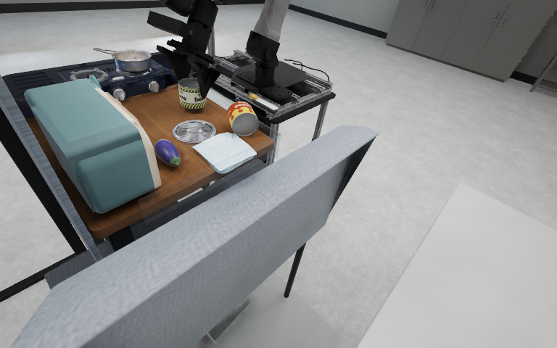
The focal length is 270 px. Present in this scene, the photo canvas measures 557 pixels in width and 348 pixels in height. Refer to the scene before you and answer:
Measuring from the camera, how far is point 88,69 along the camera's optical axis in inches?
28.91

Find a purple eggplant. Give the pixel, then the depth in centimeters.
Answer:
[168,150], 52.0 centimeters

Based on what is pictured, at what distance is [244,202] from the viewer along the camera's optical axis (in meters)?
0.341

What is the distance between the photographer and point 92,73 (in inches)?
28.09

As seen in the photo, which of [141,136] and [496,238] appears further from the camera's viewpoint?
[496,238]

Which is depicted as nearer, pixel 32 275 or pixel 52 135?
pixel 52 135

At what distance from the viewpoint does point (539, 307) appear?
36.9 cm

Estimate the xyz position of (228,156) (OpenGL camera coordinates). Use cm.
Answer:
(-10.8, 3.7, -57.2)

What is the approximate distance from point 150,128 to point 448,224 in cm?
65.1

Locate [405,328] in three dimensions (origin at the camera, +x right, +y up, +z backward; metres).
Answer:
(0.155, -0.188, -0.326)

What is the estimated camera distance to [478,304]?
14.22 inches

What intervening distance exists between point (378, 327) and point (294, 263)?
0.590 m

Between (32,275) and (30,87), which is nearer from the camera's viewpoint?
(30,87)

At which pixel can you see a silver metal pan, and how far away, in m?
(140, 62), 0.722 m

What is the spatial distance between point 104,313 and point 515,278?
53.3 cm

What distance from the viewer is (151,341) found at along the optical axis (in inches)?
15.53

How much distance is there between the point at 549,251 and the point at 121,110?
738mm

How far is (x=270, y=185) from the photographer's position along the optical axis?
14.69 inches

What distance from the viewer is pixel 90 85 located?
45.7cm

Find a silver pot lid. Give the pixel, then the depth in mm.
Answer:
(200, 129), 644 mm
